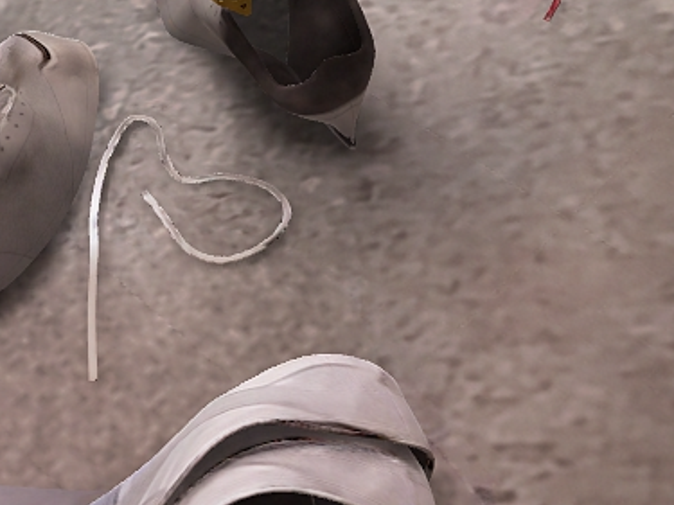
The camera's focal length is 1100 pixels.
Question: Looking at this photo, what's the depth of point (171, 11) in centimetres? A rough figure will do.
Answer: 81 cm

Question: From this vantage point, how far off is point (347, 40) in centimetres? A rough figure will do.
Answer: 75 cm

Question: Between point (299, 369) and the loose white lace located at (94, 243), which is nearer the lens?
Answer: Point (299, 369)

Question: Tell me how far into the scene the taupe-grey shoe located at (24, 101) sits, measured from the camera. In centimetres, please. A rough figure will do.
Answer: 70 cm

